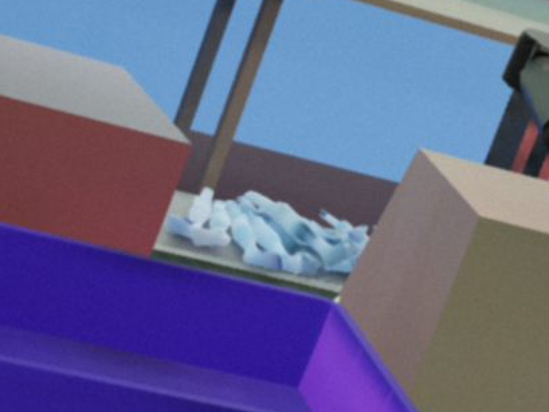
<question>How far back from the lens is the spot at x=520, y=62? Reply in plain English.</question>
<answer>Somewhere near 14.5 ft.</answer>
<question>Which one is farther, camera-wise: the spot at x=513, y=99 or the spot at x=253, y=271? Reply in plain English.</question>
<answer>The spot at x=513, y=99 is deeper.</answer>
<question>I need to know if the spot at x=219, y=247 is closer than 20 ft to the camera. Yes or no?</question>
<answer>Yes</answer>
